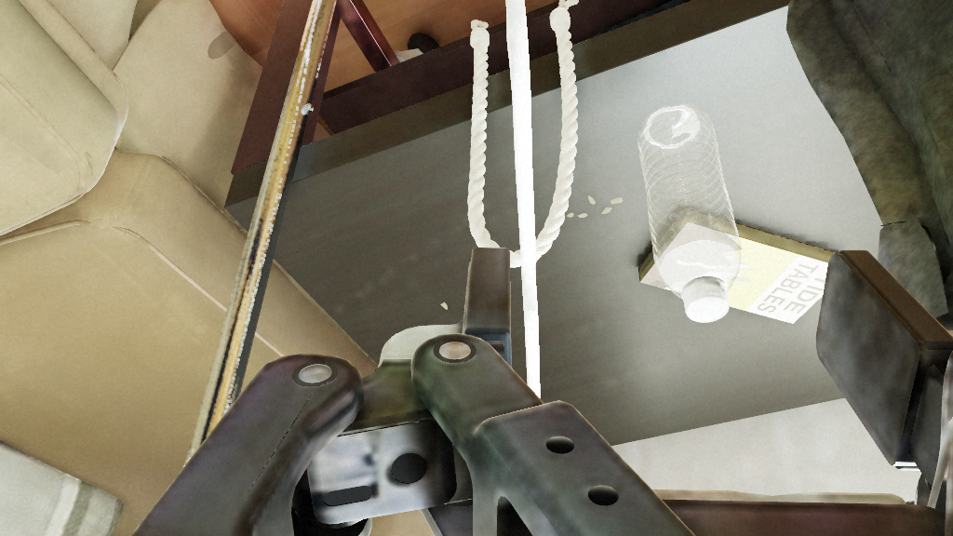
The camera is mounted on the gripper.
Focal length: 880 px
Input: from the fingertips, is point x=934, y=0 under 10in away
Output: No
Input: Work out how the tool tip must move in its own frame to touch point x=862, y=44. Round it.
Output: 7in right, 1in down, 15in forward
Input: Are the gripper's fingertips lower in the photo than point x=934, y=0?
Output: Yes
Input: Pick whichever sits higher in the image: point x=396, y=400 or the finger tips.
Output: The finger tips
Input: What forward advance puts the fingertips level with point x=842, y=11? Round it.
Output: 16in
